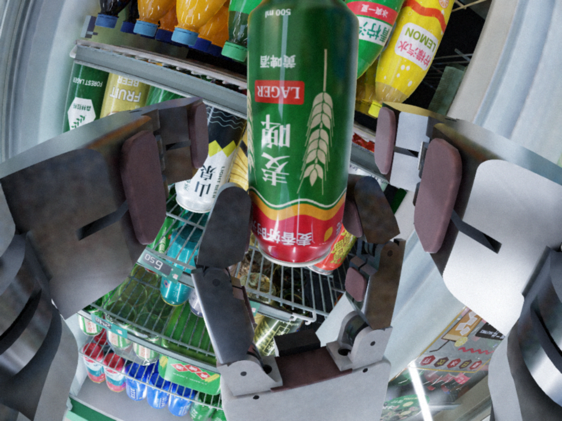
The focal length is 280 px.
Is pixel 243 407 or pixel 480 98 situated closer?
pixel 243 407

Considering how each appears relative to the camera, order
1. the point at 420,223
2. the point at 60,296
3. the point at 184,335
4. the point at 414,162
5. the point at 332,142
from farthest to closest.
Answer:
the point at 184,335 → the point at 332,142 → the point at 414,162 → the point at 420,223 → the point at 60,296

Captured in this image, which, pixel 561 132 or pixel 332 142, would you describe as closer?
pixel 332 142

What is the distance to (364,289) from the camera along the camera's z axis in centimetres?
19.9

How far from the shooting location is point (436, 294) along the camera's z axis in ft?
0.90

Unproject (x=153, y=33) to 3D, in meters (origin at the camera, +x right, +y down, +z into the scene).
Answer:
(-0.165, -0.229, 0.288)

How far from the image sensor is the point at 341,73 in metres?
0.13

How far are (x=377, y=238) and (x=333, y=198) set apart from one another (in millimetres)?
53

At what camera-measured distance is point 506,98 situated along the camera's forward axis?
0.711 ft

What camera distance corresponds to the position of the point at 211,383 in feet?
1.71

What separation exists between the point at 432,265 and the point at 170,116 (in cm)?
32.4

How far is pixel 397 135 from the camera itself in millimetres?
108

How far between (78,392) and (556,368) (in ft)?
3.38

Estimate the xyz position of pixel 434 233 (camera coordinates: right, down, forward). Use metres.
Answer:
(0.039, 0.006, 0.065)

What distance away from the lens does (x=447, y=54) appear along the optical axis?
65.1cm

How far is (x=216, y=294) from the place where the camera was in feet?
0.56

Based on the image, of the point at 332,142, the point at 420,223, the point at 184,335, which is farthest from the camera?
the point at 184,335

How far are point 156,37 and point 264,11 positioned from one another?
1.072 ft

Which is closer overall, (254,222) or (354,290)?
(254,222)

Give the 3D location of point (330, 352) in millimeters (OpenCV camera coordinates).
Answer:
(45, 127, 229)

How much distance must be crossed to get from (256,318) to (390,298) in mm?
291

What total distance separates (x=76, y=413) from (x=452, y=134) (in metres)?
1.05

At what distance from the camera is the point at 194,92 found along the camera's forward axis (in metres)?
0.27
